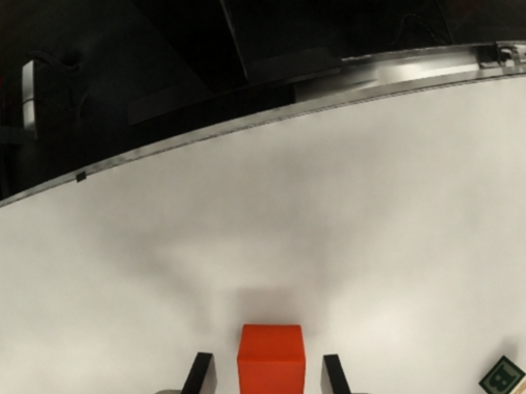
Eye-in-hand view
### If the end effector travels 40 millimetres straight along where it's pointed, does it stop short of pixel [35, 290]?
No

### gripper pushed 35 millimetres where it points... still short of pixel [10, 343]?
No

### to point at pixel [35, 290] how must the gripper move in left right and up down
Reply in plain English.
Roughly 161 millimetres to the left and 11 millimetres up.

### Tell me if pixel [10, 343] is further right than the fingers.
No

